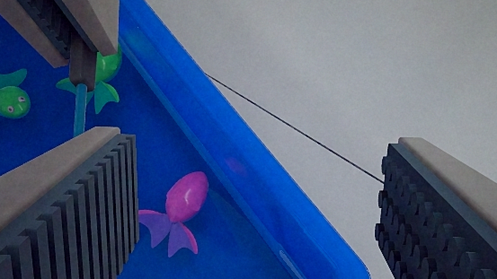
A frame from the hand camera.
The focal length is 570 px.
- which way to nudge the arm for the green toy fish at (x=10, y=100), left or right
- Left
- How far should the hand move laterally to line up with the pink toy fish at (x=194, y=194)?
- Left: 1.1 in
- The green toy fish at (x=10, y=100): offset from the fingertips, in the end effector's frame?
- Left: 4.9 in, down: 0.4 in, forward: 7.4 in
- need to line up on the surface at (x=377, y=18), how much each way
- Right: 2.6 in, up: 1.1 in
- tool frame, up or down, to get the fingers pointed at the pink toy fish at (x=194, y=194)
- Down
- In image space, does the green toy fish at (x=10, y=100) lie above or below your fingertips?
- Above
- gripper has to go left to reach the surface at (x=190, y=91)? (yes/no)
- Yes
